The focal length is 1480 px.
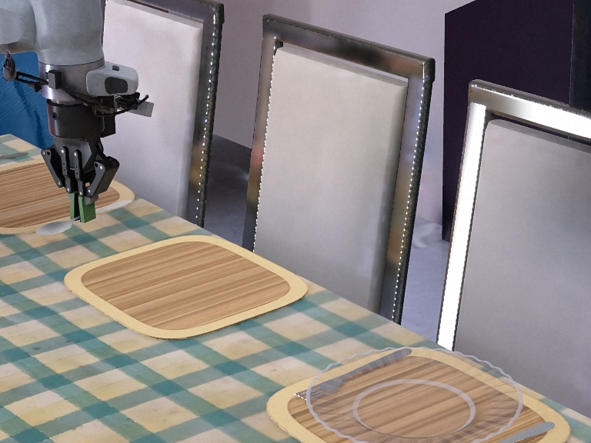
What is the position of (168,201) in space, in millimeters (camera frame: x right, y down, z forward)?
(-193, -30, 2256)

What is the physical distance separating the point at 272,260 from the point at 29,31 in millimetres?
466

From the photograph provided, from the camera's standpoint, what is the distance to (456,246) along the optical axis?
178.5 centimetres

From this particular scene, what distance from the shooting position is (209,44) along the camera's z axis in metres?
2.151

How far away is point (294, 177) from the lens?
6.678 feet

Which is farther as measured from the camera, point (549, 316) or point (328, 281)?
point (328, 281)

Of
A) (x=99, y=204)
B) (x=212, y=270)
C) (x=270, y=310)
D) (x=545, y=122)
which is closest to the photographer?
(x=545, y=122)

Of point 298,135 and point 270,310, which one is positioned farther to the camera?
point 298,135

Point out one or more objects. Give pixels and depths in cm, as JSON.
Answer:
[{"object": "silver spoon", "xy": [67, 224], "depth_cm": 202.8}]

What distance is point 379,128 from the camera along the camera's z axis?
6.218 ft

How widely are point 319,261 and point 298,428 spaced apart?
49.0 cm

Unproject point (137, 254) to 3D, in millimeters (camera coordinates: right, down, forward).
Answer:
(-214, 45, 1994)

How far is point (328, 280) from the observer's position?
2000 millimetres

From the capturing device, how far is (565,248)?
1.646 metres

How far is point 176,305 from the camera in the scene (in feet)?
6.038

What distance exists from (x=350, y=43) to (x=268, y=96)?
0.192m

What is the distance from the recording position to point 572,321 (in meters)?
1.648

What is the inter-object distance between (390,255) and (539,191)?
302 millimetres
